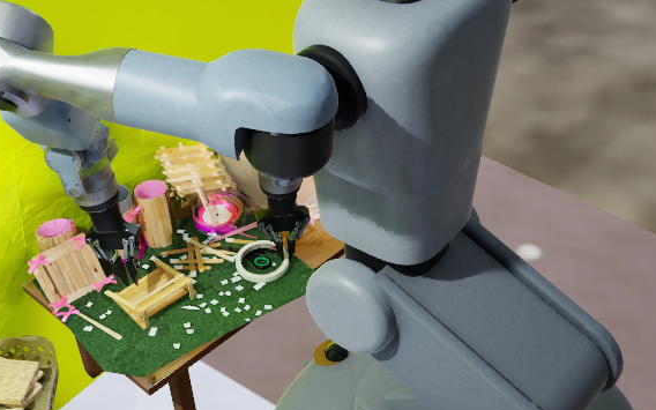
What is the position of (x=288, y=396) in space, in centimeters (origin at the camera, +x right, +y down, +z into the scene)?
(-6.6, 31.9, 162.6)

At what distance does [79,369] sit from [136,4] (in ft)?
2.62

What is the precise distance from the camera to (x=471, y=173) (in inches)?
50.81

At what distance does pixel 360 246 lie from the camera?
1.32m

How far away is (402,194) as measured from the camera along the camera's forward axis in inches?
47.77

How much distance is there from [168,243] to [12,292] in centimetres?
29.8

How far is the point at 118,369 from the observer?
1599 mm

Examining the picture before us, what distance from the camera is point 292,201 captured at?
1.66 m

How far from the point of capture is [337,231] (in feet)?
4.38

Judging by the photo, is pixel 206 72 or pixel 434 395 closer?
pixel 206 72

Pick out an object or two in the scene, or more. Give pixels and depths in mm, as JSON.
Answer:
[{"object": "green grass mat", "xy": [109, 355], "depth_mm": 1624}, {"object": "wooden stick panel", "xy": [199, 178], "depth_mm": 1894}, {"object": "white tape roll", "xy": [268, 277], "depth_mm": 1735}, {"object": "wooden stick bench", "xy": [174, 290], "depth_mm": 1677}, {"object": "pink lined stick cup", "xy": [158, 237], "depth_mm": 1815}]

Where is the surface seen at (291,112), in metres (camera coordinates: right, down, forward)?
(-0.038, -0.095, 1.013)

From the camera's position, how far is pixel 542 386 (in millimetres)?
1314

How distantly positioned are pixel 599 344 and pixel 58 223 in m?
0.95

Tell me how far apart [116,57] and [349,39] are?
25.7 cm

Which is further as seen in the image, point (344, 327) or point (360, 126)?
point (344, 327)

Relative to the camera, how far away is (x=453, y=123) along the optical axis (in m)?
1.16

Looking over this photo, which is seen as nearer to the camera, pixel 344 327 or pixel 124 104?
pixel 124 104
